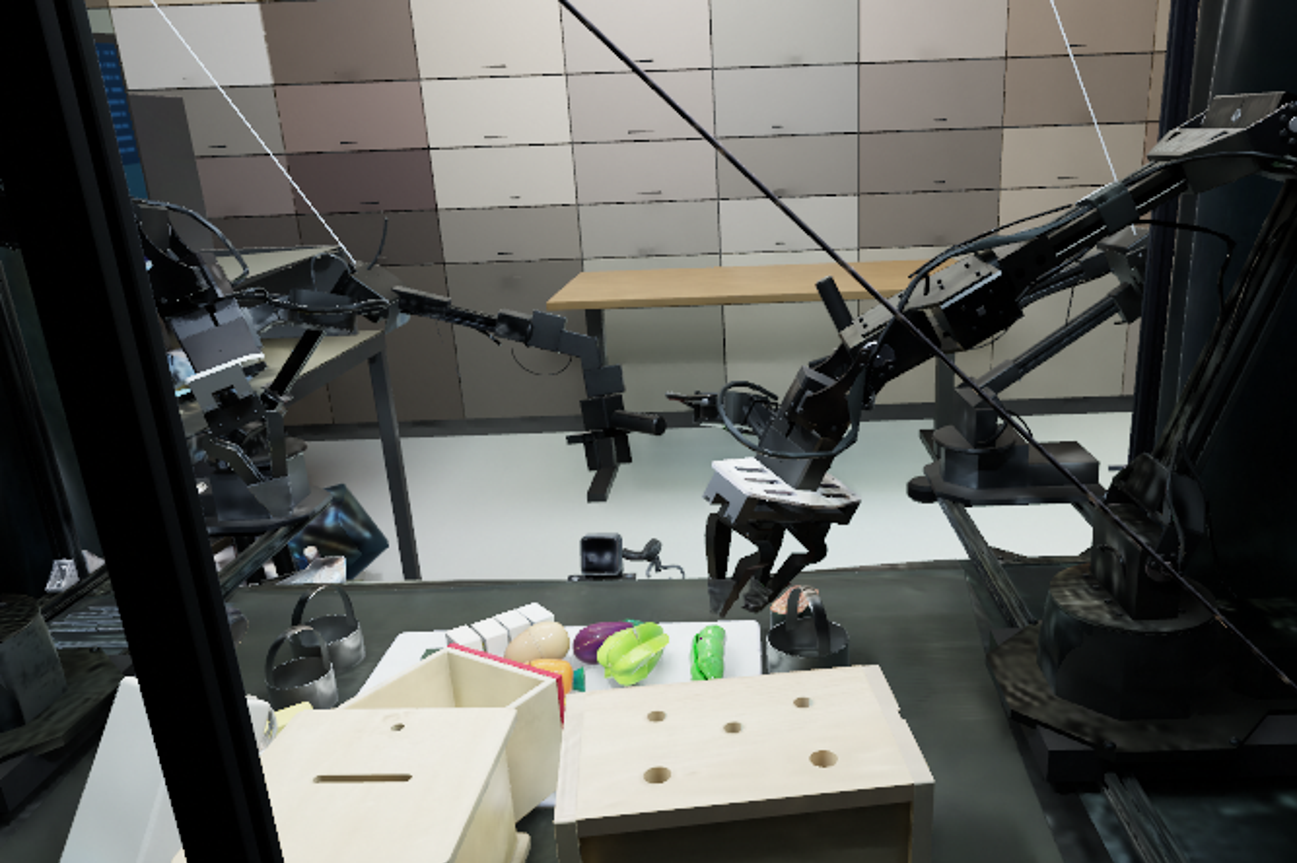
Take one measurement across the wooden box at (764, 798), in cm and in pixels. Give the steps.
Actual size ≈ 20.7 cm
Edges: (556, 798), (932, 798)
Size in pixels = 932 - 556 = 376 px
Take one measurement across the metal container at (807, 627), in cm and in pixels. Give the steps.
Actual size ≈ 6.6 cm
Edges: (770, 631), (839, 625)
Size in pixels = √((839 - 770)² + (631 - 625)²) = 69 px
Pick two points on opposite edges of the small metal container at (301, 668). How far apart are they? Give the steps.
Actual size ≈ 5.9 cm
Edges: (264, 672), (332, 665)
Size in pixels = √((332 - 264)² + (672 - 665)²) = 68 px
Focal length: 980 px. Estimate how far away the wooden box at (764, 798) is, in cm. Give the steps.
Depth = focal length · actual size / size in pixels = 980 · 20.7 / 376 = 54.0 cm
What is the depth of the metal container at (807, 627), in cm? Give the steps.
Depth = focal length · actual size / size in pixels = 980 · 6.6 / 69 = 93.7 cm
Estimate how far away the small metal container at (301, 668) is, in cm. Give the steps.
Depth = focal length · actual size / size in pixels = 980 · 5.9 / 68 = 85.0 cm
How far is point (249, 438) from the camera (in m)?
1.225
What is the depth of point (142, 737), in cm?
63.4
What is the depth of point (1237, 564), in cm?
91.5
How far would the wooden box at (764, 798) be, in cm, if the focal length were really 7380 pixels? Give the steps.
Depth = focal length · actual size / size in pixels = 7380 · 20.7 / 376 = 406.3 cm
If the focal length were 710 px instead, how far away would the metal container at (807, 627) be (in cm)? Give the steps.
Depth = focal length · actual size / size in pixels = 710 · 6.6 / 69 = 67.9 cm
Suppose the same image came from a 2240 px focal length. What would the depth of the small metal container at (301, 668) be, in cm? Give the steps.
Depth = focal length · actual size / size in pixels = 2240 · 5.9 / 68 = 194.4 cm
